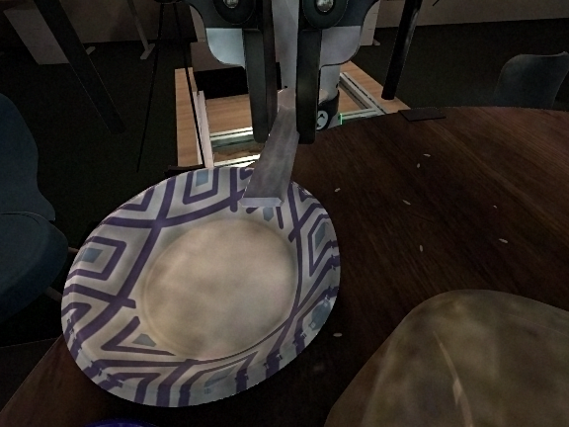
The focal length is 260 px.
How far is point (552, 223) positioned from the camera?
0.653 feet

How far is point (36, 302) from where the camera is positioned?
132.2cm

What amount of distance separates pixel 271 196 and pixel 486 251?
19.5 cm

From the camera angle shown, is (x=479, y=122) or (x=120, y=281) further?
(x=479, y=122)

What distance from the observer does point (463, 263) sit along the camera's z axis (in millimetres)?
178

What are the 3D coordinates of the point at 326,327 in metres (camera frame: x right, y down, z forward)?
(0.025, 0.067, 0.152)

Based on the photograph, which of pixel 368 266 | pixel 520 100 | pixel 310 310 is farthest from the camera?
pixel 520 100

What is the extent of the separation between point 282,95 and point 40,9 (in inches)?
27.36

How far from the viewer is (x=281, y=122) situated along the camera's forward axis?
0.351ft

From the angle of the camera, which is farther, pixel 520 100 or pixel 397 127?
pixel 520 100

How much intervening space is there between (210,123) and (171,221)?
2.215ft

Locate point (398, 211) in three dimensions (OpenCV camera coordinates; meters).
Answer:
(0.094, -0.002, 0.212)

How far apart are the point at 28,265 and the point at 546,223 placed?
1.33 metres

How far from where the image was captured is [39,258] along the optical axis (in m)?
0.96

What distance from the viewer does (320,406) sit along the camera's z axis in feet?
0.42

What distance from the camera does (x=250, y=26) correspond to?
0.08 metres

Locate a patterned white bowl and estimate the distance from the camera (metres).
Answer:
[207, 298], 0.165 metres

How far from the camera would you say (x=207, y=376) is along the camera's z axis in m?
0.11
